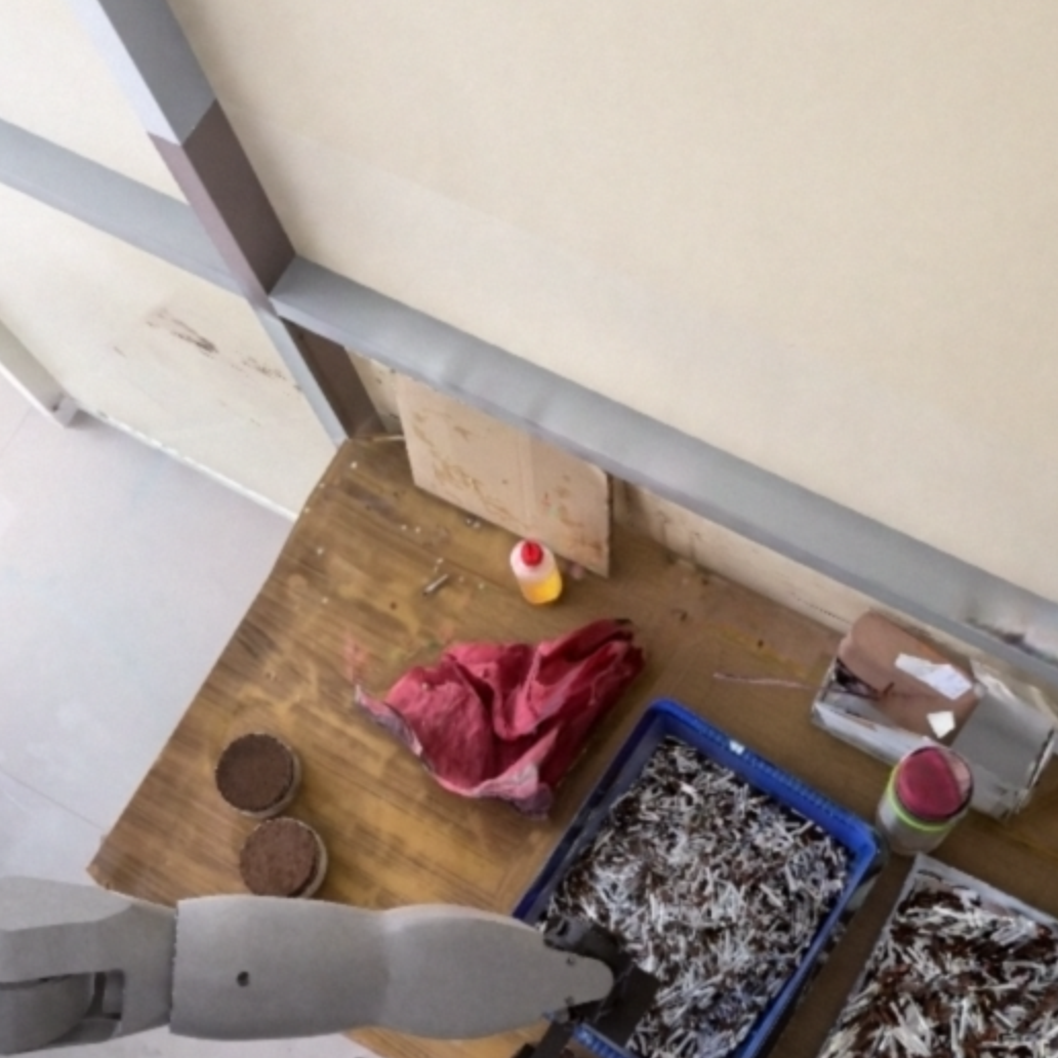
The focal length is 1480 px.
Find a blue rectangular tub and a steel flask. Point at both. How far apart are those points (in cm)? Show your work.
Blue rectangular tub: at (653, 720), depth ≈ 144.9 cm
Steel flask: at (925, 792), depth ≈ 125.9 cm
Offset across the image ≈ 21.6 cm
Depth offset = 144.9 - 125.9 = 19.0 cm
Straight-line distance = √(offset across the image² + depth offset²) = √(21.6² + 19.0²) = 28.8 cm
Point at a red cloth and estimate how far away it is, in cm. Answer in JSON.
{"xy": [480, 743], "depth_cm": 148.7}
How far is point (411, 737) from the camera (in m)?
1.52
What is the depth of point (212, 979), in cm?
106.5
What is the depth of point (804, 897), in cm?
140.6
